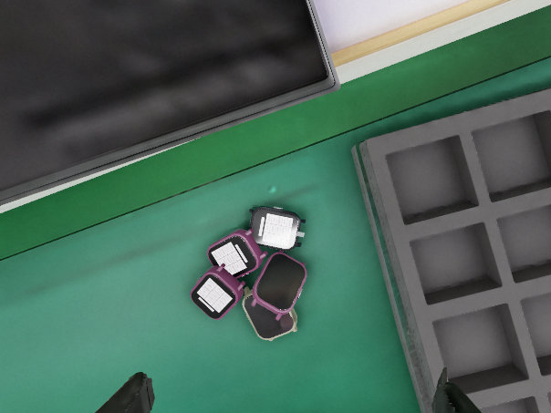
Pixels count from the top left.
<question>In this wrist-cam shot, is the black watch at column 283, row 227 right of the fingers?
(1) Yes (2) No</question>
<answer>(2)</answer>
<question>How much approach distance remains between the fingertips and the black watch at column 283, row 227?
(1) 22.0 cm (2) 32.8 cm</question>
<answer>(1)</answer>
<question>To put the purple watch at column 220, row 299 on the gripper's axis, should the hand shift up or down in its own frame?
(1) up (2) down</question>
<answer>(2)</answer>
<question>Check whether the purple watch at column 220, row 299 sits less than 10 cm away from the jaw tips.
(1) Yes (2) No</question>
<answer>(2)</answer>
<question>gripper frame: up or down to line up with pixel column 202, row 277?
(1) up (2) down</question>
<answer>(2)</answer>
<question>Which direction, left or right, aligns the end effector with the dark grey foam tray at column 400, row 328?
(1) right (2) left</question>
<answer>(1)</answer>
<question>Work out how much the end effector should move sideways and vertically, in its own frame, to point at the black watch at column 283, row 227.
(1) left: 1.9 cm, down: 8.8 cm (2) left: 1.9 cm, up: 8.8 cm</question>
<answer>(1)</answer>
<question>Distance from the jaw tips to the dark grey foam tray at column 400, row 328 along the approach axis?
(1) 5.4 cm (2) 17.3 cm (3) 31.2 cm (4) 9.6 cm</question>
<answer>(2)</answer>
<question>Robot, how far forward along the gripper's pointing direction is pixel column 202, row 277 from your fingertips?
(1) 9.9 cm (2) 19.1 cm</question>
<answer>(2)</answer>
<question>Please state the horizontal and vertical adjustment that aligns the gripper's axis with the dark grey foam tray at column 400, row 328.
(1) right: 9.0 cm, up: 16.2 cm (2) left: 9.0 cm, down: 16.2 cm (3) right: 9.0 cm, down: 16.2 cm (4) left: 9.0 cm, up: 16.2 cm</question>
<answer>(3)</answer>
